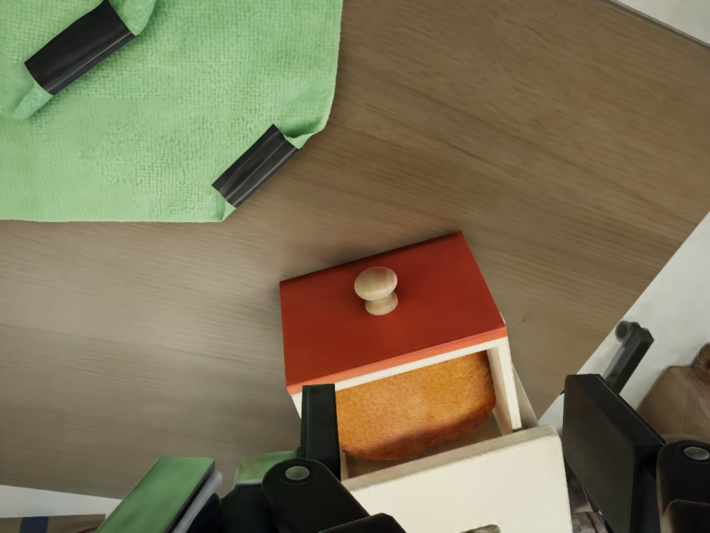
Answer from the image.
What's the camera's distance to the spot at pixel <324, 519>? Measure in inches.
Approximately 4.2 in.

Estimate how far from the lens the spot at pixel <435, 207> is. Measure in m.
That's 0.420 m.

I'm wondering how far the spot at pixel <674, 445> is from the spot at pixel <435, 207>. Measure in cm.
My estimate is 30.0 cm.

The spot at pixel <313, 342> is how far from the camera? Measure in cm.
I'd say 38.4 cm.

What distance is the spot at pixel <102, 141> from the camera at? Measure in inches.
14.3 in, roughly.

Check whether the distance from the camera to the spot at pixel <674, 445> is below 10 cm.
no

